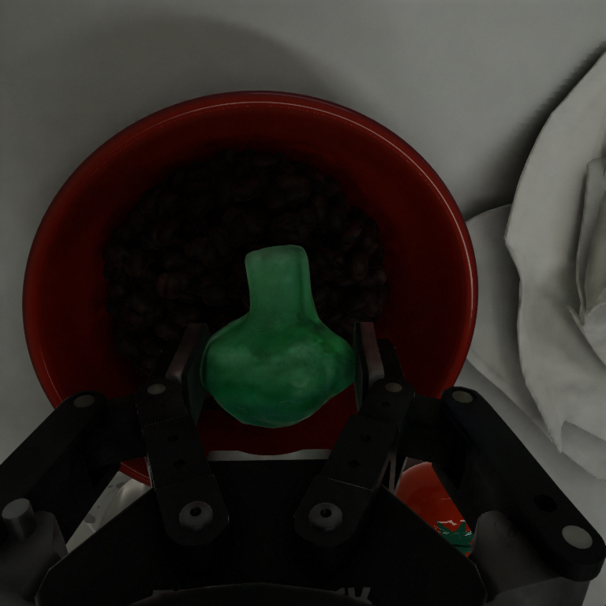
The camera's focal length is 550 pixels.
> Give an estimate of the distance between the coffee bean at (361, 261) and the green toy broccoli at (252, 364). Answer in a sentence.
As the crow flies, the coffee bean at (361, 261) to the green toy broccoli at (252, 364) is 7.7 cm.
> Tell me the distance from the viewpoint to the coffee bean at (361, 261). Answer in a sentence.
The distance between the lens and the coffee bean at (361, 261) is 22.6 cm.
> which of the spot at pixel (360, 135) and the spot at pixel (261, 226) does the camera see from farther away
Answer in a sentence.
For the spot at pixel (360, 135) versus the spot at pixel (261, 226), the deeper object is the spot at pixel (261, 226).
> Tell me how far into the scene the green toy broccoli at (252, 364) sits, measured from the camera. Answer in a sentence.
The green toy broccoli at (252, 364) lies at roughly 17.1 cm from the camera.
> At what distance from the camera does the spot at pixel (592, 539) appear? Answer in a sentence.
The range from the camera to the spot at pixel (592, 539) is 10.8 cm.
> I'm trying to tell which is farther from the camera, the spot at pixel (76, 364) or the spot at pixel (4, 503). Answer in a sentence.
Of the spot at pixel (76, 364) and the spot at pixel (4, 503), the more distant from the viewpoint is the spot at pixel (76, 364).
